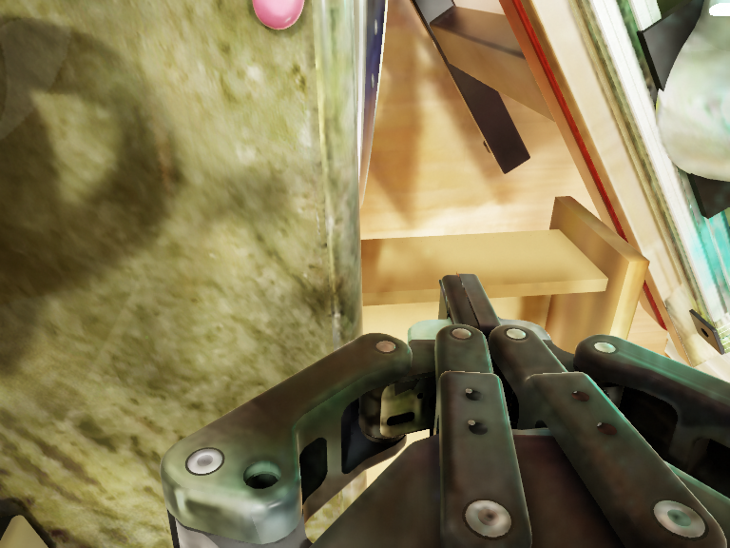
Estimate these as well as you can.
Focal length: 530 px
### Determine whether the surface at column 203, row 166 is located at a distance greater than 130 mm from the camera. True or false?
true

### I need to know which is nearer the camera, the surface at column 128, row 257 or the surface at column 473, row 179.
surface at column 128, row 257

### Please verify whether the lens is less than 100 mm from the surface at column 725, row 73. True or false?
false

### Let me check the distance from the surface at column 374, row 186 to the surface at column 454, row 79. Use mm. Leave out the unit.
335

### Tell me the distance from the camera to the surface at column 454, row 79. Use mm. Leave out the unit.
1004

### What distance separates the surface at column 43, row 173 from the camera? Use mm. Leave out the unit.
265

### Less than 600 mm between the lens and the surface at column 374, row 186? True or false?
false

